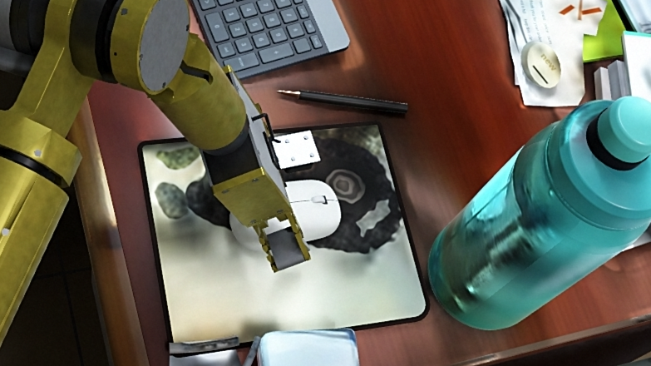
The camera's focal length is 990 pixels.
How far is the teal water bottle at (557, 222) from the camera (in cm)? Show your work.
Actual size ≈ 10.5 cm
Endpoints: (503, 168), (600, 265)
Apparent size = √((600 − 503)² + (265 − 168)²) = 137 px
Distance = focal length × actual size ÷ apparent size = 990 × 10.5 ÷ 137 = 75.9 cm
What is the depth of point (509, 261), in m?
0.793
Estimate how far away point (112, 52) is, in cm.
55.4
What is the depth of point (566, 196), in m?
0.706
